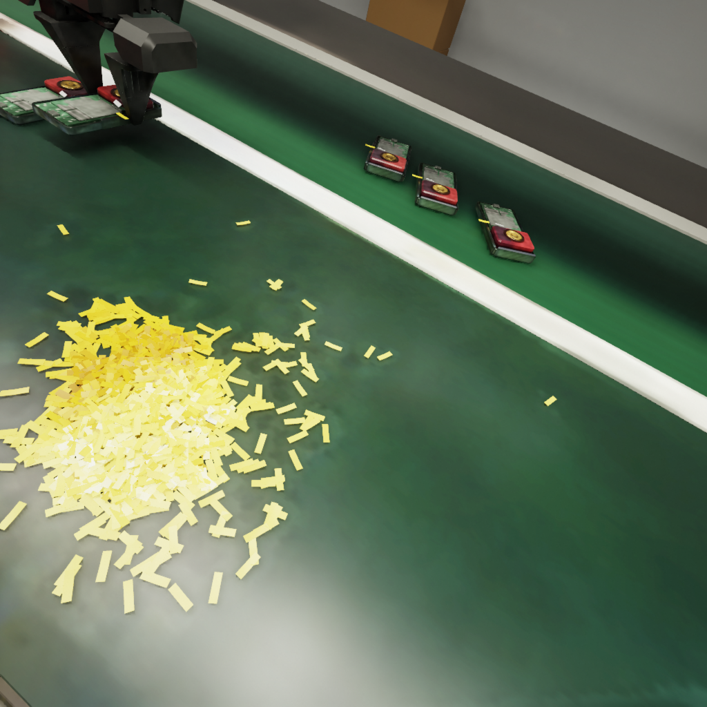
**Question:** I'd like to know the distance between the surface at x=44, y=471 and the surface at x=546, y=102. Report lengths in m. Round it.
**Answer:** About 1.21 m apart.

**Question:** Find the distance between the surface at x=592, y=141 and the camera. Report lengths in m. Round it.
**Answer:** Depth: 0.89 m.

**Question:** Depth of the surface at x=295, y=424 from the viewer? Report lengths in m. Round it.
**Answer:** The surface at x=295, y=424 sits about 0.28 m away.

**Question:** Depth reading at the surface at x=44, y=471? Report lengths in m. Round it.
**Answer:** Looks like 0.23 m.

